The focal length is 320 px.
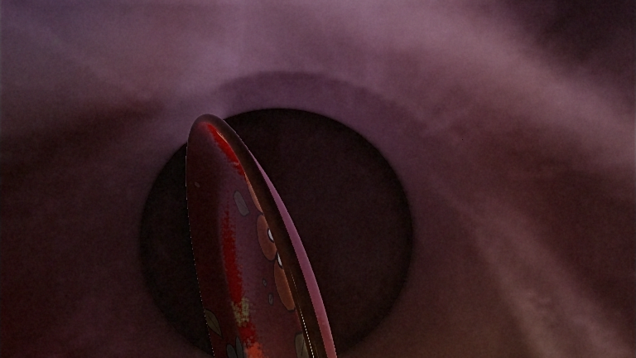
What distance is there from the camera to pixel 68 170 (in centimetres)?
11.7

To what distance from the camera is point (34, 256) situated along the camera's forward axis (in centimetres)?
12.4

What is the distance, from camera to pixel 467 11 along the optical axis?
0.05m

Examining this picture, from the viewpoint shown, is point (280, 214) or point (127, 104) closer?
point (280, 214)

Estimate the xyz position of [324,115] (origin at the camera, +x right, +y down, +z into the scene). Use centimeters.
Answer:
(0.4, -4.2, 20.9)

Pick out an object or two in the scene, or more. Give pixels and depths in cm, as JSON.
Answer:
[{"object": "red plate", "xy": [253, 289], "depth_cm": 13.7}]

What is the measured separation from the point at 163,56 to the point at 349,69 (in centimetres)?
5.5

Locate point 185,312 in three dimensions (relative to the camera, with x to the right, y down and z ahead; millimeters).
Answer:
(-93, 93, 222)

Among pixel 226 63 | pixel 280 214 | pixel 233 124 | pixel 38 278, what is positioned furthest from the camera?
pixel 233 124

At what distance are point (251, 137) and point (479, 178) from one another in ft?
0.46

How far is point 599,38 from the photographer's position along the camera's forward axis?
4.7 cm

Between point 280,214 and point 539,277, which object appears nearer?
point 280,214

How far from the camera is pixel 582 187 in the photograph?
8.2 centimetres

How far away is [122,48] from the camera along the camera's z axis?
7.4 centimetres

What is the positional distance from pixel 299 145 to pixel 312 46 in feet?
0.41

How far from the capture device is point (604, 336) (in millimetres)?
96

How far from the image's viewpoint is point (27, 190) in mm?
105

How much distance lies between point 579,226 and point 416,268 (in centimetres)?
13.8
